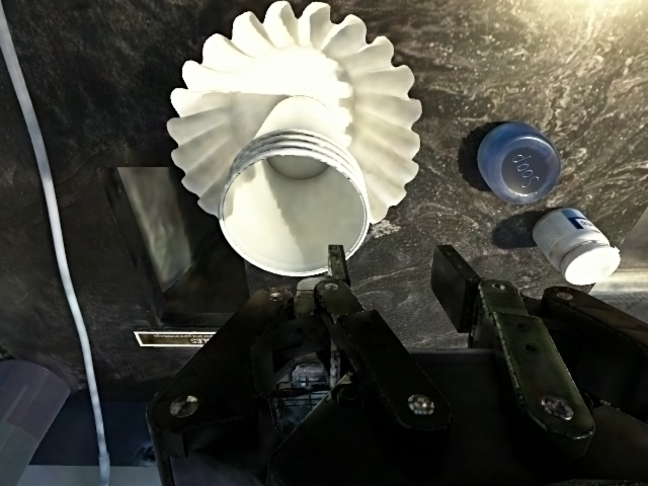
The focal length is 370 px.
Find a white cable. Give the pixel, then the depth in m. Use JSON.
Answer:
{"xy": [5, 37], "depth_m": 0.249}

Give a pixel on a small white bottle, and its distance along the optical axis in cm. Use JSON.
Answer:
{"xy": [572, 226], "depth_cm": 35.4}

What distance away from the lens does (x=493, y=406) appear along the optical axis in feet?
0.264

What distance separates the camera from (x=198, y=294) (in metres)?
0.650

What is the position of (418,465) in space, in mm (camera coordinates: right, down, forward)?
(17, 40, 67)

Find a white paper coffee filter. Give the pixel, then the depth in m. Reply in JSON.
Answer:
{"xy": [243, 93], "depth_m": 0.299}

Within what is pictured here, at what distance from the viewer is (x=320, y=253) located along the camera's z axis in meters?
0.248

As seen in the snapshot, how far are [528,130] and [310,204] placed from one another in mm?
184

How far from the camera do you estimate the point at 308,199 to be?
0.959 feet

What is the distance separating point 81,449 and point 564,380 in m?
0.684

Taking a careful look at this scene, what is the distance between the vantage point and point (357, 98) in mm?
303

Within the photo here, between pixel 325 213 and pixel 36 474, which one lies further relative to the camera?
pixel 36 474

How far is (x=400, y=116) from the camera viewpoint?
0.867 feet

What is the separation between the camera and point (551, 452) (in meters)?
0.069

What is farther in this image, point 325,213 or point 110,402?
point 110,402

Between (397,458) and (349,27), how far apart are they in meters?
0.241

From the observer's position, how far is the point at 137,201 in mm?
465

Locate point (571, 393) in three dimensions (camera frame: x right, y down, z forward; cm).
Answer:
(4.9, 3.0, 7.6)

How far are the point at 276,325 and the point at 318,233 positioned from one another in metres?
0.156

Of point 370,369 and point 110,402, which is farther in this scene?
point 110,402
